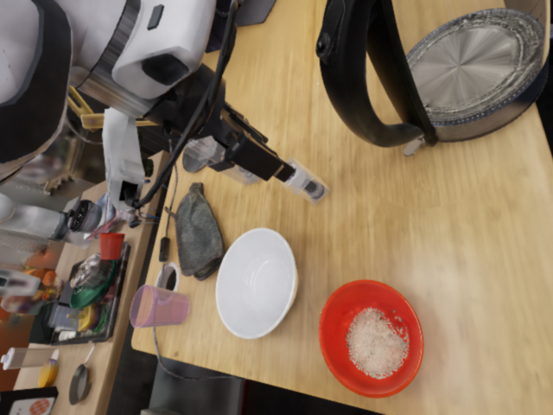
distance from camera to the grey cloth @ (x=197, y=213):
617 mm.
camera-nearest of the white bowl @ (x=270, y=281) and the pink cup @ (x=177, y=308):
The white bowl.
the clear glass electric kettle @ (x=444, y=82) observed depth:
268 mm.
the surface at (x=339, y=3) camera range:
212 mm.
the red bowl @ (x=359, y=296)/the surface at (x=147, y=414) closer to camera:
The red bowl @ (x=359, y=296).
